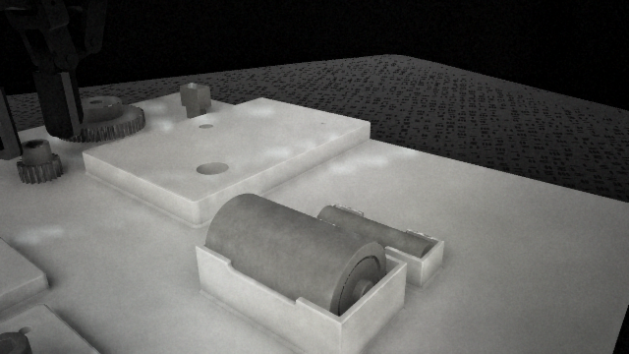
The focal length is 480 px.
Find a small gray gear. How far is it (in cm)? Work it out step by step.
Position in the image: (29, 171)
Edge pixels: (32, 139), (43, 182)
Size in the image = √((43 − 32)² + (182 − 139)²) = 44 px
Actual size ≈ 2.6 cm
Depth = focal length × actual size ÷ size in the image = 480 × 2.6 ÷ 44 = 28.4 cm
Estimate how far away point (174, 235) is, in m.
0.220
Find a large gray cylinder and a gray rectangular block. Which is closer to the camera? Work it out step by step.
Large gray cylinder: at (293, 270), depth ≈ 15.1 cm
Gray rectangular block: at (199, 103), depth ≈ 36.4 cm
Depths: 15.1 < 36.4
Closer to the camera: large gray cylinder
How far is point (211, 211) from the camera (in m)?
0.230
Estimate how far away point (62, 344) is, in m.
0.147
